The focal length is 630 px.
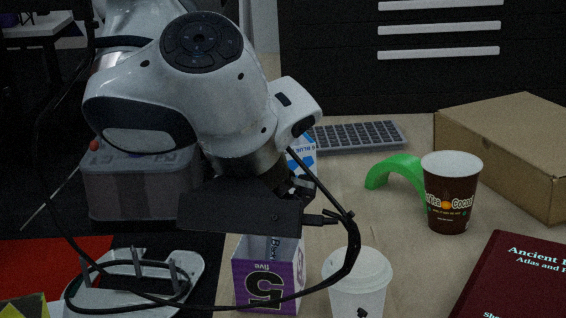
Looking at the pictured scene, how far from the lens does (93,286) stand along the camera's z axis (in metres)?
2.372

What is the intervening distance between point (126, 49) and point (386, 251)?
1.669 ft

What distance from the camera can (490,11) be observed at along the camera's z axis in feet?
4.287

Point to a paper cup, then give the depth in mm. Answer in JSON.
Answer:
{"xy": [462, 170], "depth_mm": 974}

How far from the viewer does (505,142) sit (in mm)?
1041

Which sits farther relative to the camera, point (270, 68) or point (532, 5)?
point (270, 68)

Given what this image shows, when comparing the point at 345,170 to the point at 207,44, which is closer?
the point at 207,44

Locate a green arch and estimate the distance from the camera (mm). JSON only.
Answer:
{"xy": [410, 165], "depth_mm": 1022}

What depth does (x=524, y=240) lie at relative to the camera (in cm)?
86.1

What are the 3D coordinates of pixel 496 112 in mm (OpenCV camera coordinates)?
(393, -86, 1163)

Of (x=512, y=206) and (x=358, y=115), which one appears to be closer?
(x=512, y=206)

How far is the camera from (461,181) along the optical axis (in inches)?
35.60

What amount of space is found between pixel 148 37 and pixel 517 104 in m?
0.821

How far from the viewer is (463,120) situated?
1141 millimetres

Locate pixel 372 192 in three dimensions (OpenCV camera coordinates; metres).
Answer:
(0.156, 0.058, 1.092)

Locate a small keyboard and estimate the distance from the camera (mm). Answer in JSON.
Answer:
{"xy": [383, 137], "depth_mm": 1248}

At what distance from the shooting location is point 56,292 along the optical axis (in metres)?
2.352

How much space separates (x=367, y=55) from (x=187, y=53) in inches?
34.74

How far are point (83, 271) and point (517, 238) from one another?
180.4 cm

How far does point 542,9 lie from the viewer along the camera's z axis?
1.297 meters
